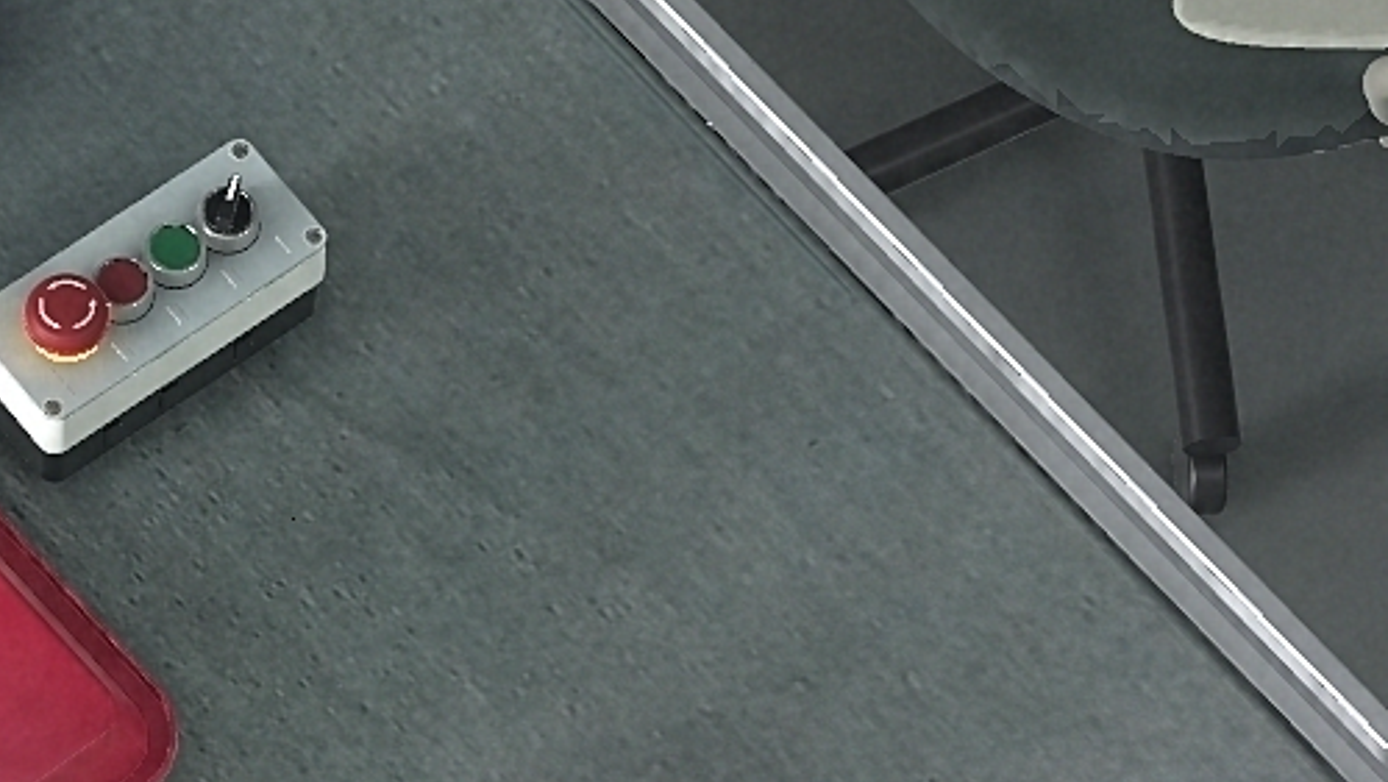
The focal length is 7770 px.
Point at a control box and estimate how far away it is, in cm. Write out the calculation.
Location: (70, 315)
Endpoints: (94, 229), (200, 390)
Size in pixels = √((200 - 94)² + (390 - 229)²) = 193 px
Real size ≈ 9.2 cm
Depth = focal length · real size / size in pixels = 7770 · 9.2 / 193 = 370.4 cm
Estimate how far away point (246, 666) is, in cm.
350.1
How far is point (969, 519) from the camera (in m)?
3.547
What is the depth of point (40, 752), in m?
3.411
